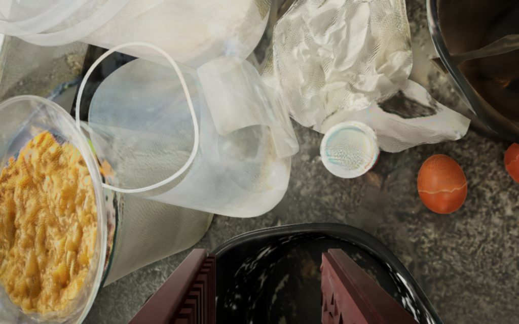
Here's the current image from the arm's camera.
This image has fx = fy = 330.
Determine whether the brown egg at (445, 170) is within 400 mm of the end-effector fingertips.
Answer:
yes
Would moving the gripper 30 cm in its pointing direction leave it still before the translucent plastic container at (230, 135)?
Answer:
no
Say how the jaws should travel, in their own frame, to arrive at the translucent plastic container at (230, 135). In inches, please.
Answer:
Go 1.0 in to the left, 2.1 in up and 6.5 in forward.
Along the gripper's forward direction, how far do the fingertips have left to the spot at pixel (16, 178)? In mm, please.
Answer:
Approximately 225 mm.
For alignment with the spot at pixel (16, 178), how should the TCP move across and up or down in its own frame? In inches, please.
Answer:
Aligning the claw with the spot at pixel (16, 178) in the gripper frame takes 9.4 in to the left and 0.6 in up.
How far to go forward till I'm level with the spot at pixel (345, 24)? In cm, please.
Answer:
The spot at pixel (345, 24) is 23.6 cm ahead.
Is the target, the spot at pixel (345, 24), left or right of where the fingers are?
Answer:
That's right.
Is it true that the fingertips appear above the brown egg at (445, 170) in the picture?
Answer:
No.
